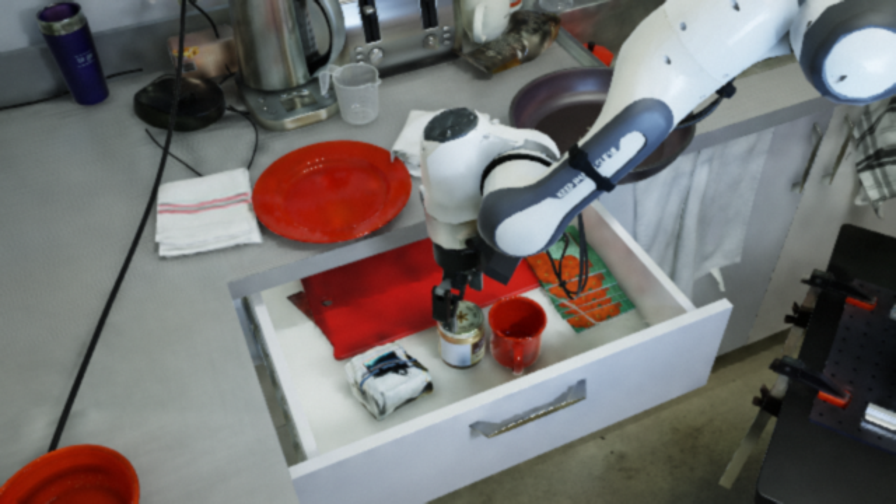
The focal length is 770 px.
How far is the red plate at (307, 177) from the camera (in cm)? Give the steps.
True size: about 25.6 cm
Opposite edges: (253, 191), (411, 191)
Size in pixels = 411 - 253 = 158 px
Depth = focal length * true size / size in pixels = 770 * 25.6 / 158 = 124.8 cm
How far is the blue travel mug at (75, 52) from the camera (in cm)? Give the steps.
True size: about 7.8 cm
Opposite edges: (55, 62), (95, 44)
Size in pixels = sqrt((95 - 55)^2 + (62 - 44)^2) = 44 px
Depth = focal length * true size / size in pixels = 770 * 7.8 / 44 = 136.5 cm
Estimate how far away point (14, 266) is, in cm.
117.4
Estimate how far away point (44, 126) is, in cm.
144.1
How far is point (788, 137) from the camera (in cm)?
153.9
